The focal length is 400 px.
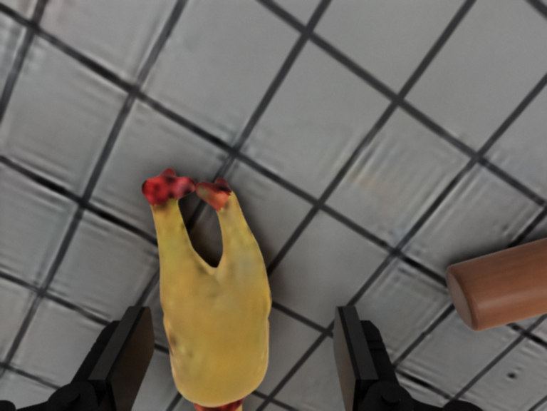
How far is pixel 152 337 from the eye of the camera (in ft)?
0.50

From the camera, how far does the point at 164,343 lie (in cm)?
17.7

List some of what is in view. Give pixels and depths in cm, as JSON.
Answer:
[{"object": "wooden rod", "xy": [504, 281], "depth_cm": 14.1}, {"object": "yellow rubber chicken", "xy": [221, 364], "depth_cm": 13.6}]

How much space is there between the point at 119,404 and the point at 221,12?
0.411 feet

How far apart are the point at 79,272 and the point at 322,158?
10.8 centimetres

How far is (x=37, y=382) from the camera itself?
18.5cm

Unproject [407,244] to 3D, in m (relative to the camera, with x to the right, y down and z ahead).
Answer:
(0.054, 0.016, 0.160)

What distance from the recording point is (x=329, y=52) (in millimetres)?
132

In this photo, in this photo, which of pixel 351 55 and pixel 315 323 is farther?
pixel 315 323

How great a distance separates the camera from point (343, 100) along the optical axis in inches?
5.42

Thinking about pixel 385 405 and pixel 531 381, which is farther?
pixel 531 381

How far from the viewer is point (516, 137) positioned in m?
0.14

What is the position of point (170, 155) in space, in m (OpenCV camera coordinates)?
(-0.037, -0.018, 0.144)

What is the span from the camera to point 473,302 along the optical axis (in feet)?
0.46

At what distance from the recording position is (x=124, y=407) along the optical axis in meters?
0.12

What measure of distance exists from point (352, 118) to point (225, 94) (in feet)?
0.15

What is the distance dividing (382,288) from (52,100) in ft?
0.47

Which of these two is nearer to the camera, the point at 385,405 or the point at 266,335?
the point at 385,405
